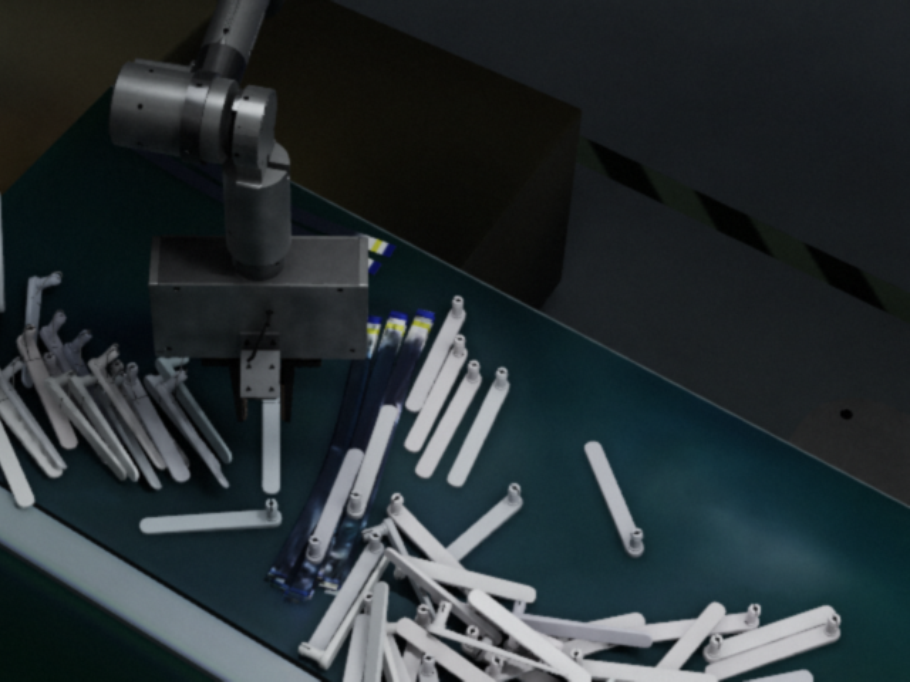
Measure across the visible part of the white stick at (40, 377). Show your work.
Real size ≈ 10.0 cm
Endpoints: (24, 331), (67, 448)
Size in pixels = sqrt((67 - 24)^2 + (448 - 331)^2) = 125 px
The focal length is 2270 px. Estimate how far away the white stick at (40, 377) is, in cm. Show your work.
Distance = focal length * real size / size in pixels = 2270 * 10.0 / 125 = 181.6 cm
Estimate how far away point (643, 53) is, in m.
2.96
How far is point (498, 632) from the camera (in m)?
1.62
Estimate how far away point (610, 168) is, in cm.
284.2
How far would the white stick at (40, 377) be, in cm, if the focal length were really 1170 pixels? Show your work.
Distance = focal length * real size / size in pixels = 1170 * 10.0 / 125 = 93.6 cm
